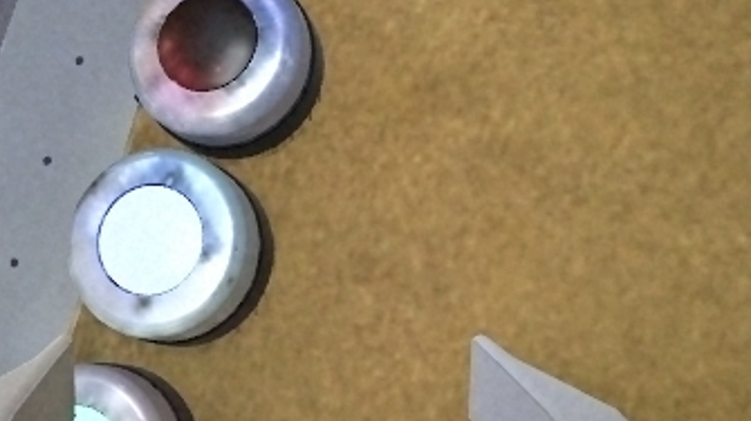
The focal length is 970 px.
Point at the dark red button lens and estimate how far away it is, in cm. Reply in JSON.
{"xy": [198, 48], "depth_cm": 35.2}
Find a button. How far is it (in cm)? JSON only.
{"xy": [285, 54], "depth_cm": 34.6}
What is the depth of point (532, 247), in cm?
34.3
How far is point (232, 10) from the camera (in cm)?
35.1
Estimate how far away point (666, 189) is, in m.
0.33
